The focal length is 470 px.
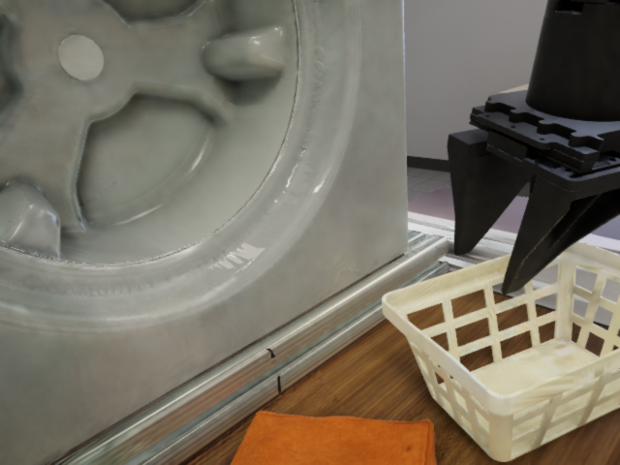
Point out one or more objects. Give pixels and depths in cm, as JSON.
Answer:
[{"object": "washing machine", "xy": [351, 176], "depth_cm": 31.6}, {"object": "cream plastic basket", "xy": [547, 384], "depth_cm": 19.4}]

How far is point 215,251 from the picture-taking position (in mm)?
287

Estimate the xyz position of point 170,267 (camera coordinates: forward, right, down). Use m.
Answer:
(0.269, -0.080, 0.020)

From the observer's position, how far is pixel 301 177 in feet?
1.021

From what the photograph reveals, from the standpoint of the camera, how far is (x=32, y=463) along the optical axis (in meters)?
0.208

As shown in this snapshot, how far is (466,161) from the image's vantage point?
284 mm

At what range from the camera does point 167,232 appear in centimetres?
30.8

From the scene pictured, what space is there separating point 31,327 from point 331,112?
8.26 inches

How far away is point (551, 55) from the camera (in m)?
0.239

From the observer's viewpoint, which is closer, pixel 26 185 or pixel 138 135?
pixel 26 185

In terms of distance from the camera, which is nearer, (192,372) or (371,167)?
(192,372)

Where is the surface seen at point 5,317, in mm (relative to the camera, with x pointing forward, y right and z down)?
(189, -123, 34)

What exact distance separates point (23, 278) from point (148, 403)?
0.087m

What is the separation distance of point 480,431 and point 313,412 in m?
0.095

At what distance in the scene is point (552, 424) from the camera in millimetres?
231

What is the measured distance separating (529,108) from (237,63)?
7.32 inches

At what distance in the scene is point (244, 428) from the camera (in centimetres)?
27.4
